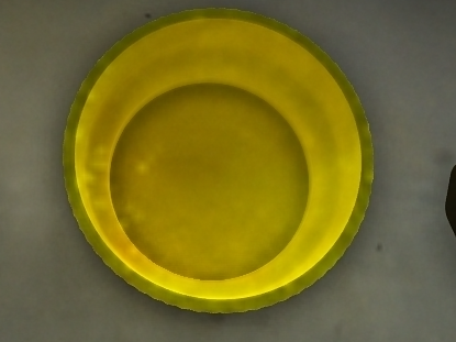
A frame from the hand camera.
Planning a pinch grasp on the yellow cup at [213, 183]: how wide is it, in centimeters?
5.7 centimeters

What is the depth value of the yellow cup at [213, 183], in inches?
5.6 inches

